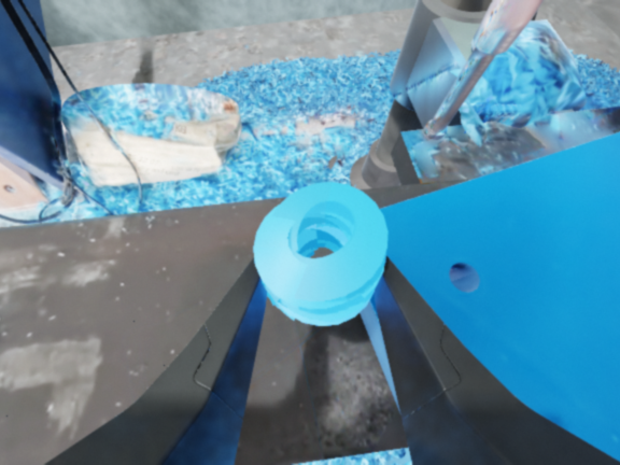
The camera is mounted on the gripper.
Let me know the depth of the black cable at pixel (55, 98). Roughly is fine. It's roughly 62 cm from the lens.
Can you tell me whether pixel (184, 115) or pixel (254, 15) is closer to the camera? Pixel (184, 115) sits closer.
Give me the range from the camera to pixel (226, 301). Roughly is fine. The camera is 8 cm from pixel (226, 301).
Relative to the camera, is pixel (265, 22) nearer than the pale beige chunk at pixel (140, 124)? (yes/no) No.
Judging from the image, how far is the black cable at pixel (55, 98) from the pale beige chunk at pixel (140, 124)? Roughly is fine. My estimate is 18 cm.
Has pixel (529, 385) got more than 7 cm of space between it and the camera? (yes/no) Yes.
